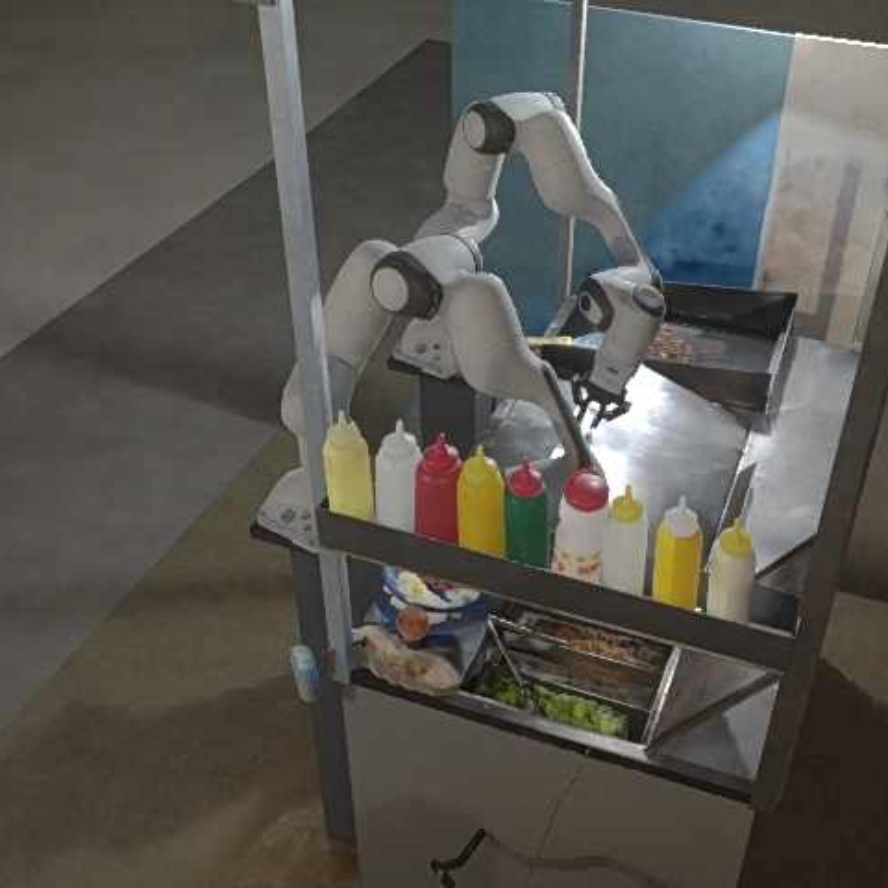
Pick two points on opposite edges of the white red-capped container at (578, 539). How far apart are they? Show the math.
Actual size ≈ 6.6 cm
Endpoints: (555, 536), (602, 543)
Size in the image = sqrt((602 - 555)^2 + (543 - 536)^2) = 48 px
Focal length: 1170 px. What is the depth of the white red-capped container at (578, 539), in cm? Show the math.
Distance from the camera = focal length * actual size / size in the image = 1170 * 6.6 / 48 = 160.9 cm
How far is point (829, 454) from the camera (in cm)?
253.4
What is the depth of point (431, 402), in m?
2.762
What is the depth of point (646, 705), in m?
2.068
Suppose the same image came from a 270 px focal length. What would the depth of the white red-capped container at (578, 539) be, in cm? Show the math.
Distance from the camera = focal length * actual size / size in the image = 270 * 6.6 / 48 = 37.1 cm
